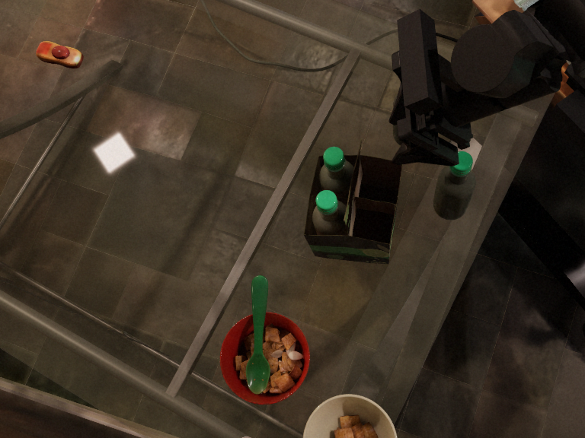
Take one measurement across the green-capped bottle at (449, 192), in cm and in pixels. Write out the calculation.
Real span ≈ 4.9 cm
Opposite edges: (434, 189), (471, 196)
Span in the image = √((471 - 434)² + (196 - 189)²) = 38 px
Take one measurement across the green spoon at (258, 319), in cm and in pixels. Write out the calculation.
Real span ≈ 15.9 cm
Opposite edges: (258, 275), (258, 394)
Span in the image = 394 - 275 = 119 px
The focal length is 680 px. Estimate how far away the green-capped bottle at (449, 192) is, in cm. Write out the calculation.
Depth = focal length · real span / span in the image = 680 · 4.9 / 38 = 87.7 cm
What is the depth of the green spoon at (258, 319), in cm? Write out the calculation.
Depth = focal length · real span / span in the image = 680 · 15.9 / 119 = 90.9 cm
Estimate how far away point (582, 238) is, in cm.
145.9
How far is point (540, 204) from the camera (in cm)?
153.9
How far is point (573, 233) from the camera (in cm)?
148.0
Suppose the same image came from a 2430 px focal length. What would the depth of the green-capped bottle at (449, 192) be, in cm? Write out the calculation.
Depth = focal length · real span / span in the image = 2430 · 4.9 / 38 = 313.3 cm
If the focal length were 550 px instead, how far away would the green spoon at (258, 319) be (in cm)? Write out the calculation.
Depth = focal length · real span / span in the image = 550 · 15.9 / 119 = 73.5 cm
